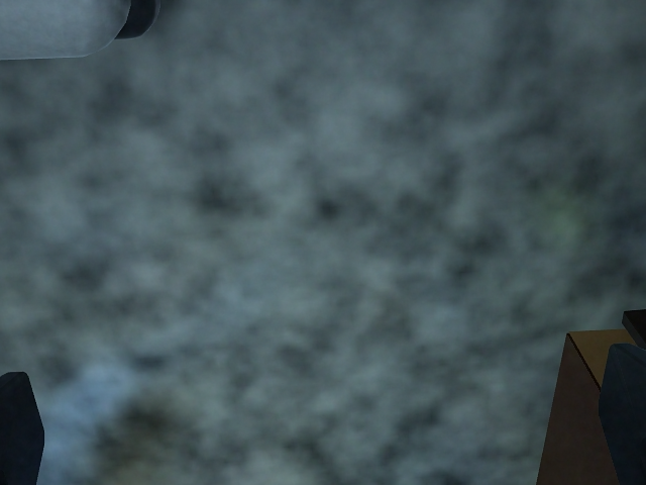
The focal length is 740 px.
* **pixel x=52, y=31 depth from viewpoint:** 0.466m
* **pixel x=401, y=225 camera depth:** 0.762m
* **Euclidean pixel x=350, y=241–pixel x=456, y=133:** 0.155m
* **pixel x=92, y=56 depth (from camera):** 0.658m
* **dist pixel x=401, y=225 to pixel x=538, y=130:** 0.164m
